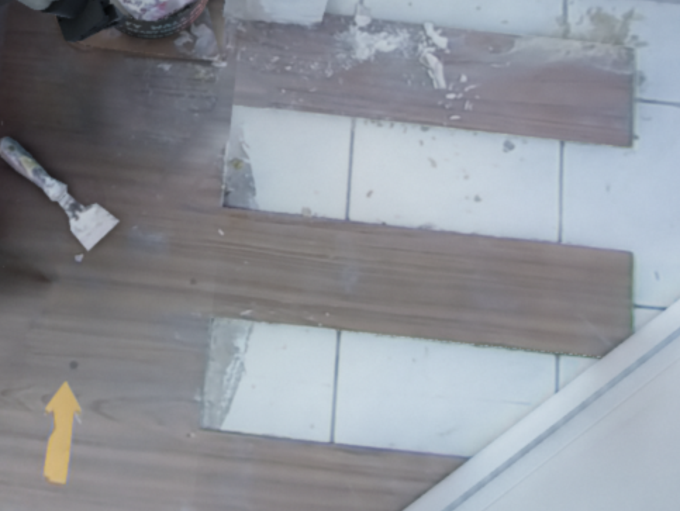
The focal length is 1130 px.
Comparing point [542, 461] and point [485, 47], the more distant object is point [485, 47].
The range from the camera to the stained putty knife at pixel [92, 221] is five feet.
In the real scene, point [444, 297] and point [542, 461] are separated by one foot, point to point.
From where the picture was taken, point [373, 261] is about five feet away.
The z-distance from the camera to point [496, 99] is five feet.
